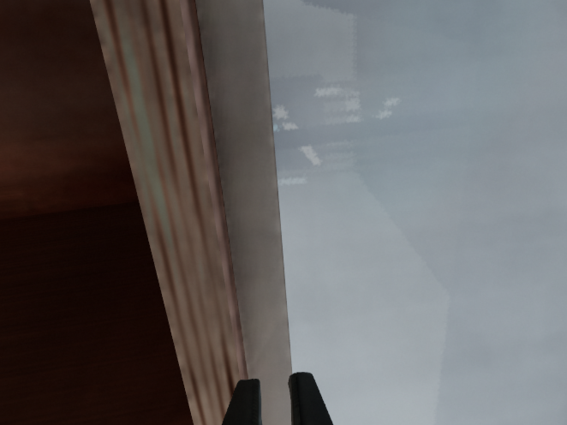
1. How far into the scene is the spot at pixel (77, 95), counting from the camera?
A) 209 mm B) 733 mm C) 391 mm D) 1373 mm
C
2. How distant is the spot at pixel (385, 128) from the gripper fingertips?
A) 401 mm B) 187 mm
A
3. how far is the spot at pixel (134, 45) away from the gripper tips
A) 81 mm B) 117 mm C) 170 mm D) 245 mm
A
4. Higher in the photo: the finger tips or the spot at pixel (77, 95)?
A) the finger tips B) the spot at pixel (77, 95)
B
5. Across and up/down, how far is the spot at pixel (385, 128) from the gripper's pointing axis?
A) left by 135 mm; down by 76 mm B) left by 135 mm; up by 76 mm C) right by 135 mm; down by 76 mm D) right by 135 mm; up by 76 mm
C
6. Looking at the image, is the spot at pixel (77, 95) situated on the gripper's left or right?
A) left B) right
A
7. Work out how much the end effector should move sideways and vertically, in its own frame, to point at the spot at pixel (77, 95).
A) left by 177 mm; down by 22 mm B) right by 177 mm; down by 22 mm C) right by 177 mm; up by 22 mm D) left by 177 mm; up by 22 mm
A
